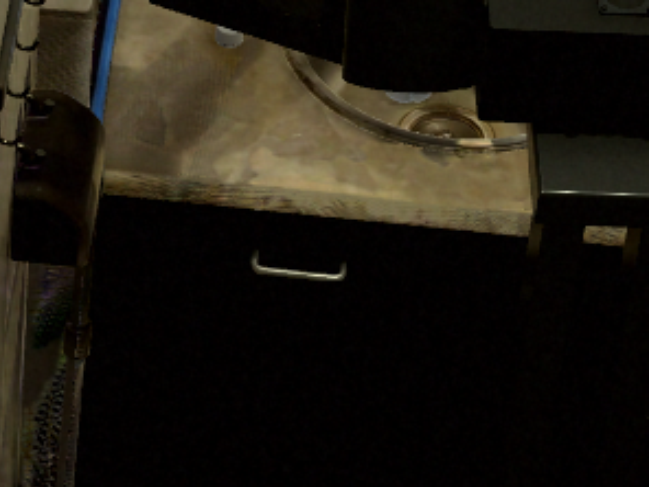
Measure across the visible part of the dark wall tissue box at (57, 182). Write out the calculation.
True span ≈ 18.5 cm
Endpoints: (53, 264), (63, 92)
Span in pixels = sqrt((63 - 53)^2 + (264 - 92)^2) = 172 px
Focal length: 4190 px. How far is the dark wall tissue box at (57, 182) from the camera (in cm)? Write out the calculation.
Depth = focal length * true span / span in pixels = 4190 * 18.5 / 172 = 450.7 cm
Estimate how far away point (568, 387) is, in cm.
465.7
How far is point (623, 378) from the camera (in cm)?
411.6
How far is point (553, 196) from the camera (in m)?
3.93
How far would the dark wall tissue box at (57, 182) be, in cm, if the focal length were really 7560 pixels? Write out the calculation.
Depth = focal length * true span / span in pixels = 7560 * 18.5 / 172 = 813.1 cm
